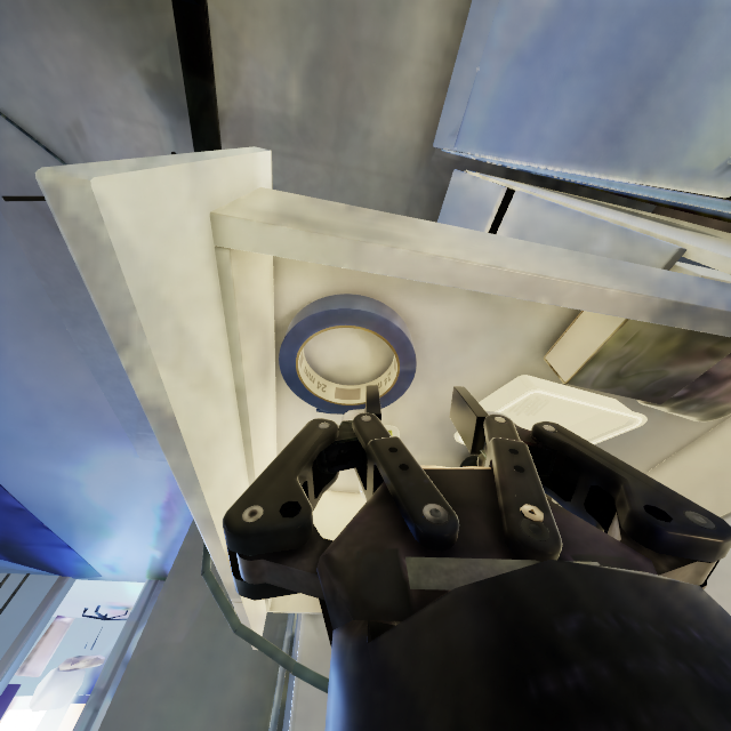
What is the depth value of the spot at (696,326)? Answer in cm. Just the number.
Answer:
14.5
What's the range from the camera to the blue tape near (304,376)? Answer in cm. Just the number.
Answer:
23.3
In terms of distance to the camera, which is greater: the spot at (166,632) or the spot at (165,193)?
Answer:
spot at (166,632)
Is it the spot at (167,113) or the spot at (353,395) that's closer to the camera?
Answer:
spot at (353,395)
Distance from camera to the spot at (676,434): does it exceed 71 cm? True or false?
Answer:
False
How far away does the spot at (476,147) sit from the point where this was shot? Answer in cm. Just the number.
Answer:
42.8
